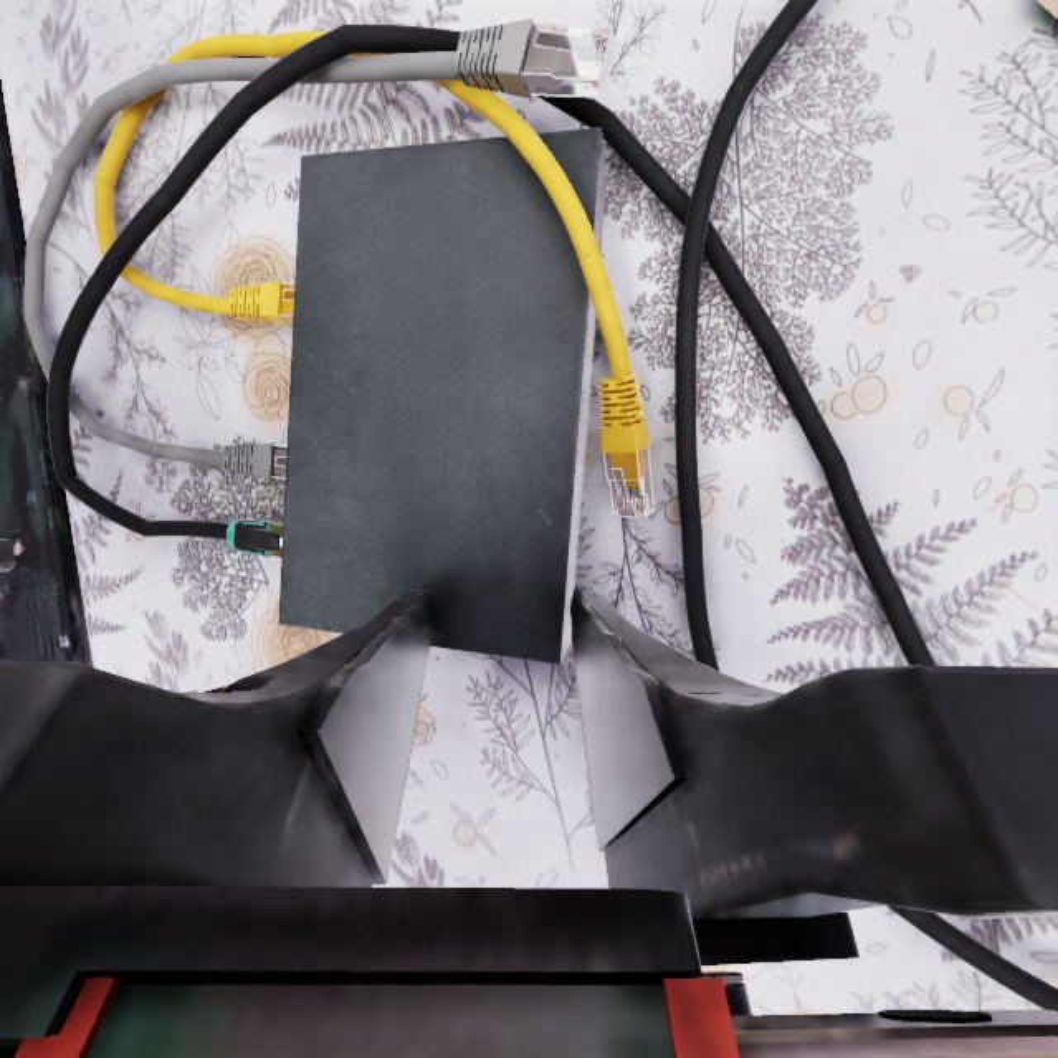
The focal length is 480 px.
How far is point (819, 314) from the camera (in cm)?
15.0
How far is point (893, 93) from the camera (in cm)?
14.4
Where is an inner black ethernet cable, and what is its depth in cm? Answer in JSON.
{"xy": [695, 260], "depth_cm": 14.2}
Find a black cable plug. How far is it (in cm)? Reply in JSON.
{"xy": [266, 541], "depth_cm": 16.9}
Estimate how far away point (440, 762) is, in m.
0.183
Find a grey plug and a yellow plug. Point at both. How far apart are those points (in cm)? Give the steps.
Grey plug: at (554, 58), depth ~ 12.4 cm
Yellow plug: at (617, 415), depth ~ 14.4 cm
Offset in the image plane ~ 9.0 cm
Depth offset = 14.4 - 12.4 = 2.0 cm
Total distance = sqrt(offset in the image plane**2 + depth offset**2) = sqrt(9.0**2 + 2.0**2) = 9.2 cm
